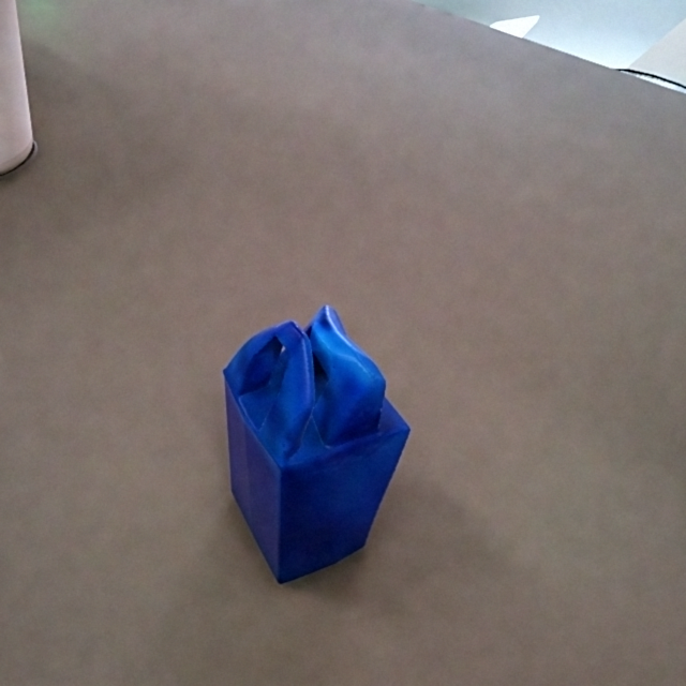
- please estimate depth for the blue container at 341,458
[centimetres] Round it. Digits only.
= 24
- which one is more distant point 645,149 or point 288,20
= point 288,20
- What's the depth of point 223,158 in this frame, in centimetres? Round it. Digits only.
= 49
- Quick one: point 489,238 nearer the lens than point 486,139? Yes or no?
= yes
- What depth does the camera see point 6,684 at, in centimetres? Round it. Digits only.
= 24
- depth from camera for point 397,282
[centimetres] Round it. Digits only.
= 40
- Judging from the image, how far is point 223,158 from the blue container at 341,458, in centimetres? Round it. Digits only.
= 31
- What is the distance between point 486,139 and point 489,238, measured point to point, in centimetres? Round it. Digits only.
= 12
